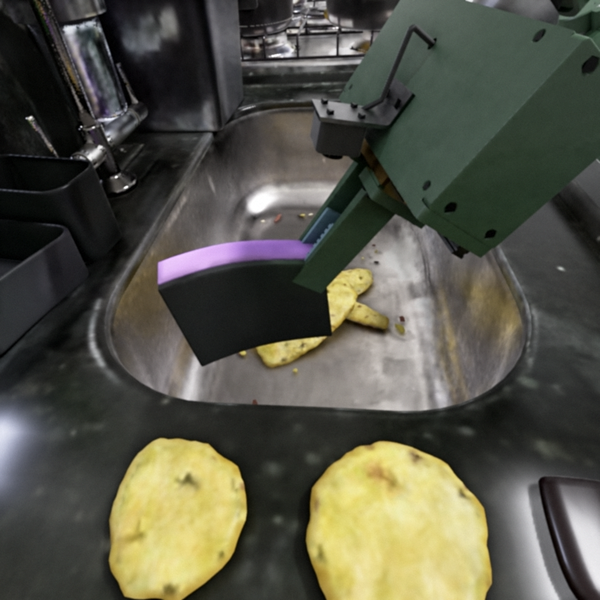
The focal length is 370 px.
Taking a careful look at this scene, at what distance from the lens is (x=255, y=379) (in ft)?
1.433

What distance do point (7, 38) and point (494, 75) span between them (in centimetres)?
46.3

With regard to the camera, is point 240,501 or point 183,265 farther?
point 183,265

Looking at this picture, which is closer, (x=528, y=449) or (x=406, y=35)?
(x=406, y=35)

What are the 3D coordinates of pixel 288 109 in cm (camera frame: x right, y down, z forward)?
(-1.8, -30.8, 60.0)

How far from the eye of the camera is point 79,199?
29.4 cm

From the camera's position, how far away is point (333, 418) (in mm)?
212

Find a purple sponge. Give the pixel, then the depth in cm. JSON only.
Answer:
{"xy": [218, 300], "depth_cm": 24.1}

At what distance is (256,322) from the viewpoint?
10.45 inches

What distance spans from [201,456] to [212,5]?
48.8 centimetres

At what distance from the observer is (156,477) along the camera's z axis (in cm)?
18.2

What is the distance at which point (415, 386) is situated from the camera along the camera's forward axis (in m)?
0.418

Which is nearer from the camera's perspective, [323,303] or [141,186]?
[323,303]

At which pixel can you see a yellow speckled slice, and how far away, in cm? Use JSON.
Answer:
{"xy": [363, 315], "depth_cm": 48.7}

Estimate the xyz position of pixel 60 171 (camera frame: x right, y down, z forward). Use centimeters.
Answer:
(-20.9, -11.2, 32.4)

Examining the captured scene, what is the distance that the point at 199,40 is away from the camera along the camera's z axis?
1.421ft

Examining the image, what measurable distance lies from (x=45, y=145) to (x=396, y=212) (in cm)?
31.3

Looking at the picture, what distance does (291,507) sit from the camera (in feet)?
0.593

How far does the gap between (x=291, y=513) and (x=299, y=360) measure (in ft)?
0.909
